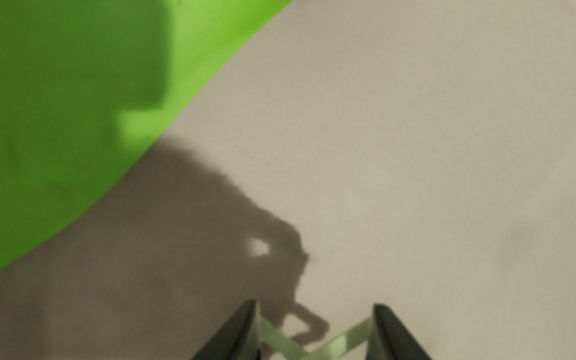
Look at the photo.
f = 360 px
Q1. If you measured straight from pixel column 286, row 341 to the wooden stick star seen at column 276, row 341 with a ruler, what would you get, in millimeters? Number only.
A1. 3

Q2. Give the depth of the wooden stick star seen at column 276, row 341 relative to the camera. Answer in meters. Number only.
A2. 0.098

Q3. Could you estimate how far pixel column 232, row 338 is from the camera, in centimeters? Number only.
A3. 7.5

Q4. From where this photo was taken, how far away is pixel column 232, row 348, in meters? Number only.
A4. 0.071

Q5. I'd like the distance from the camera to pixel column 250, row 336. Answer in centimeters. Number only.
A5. 8.0

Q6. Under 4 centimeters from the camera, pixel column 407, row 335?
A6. No.

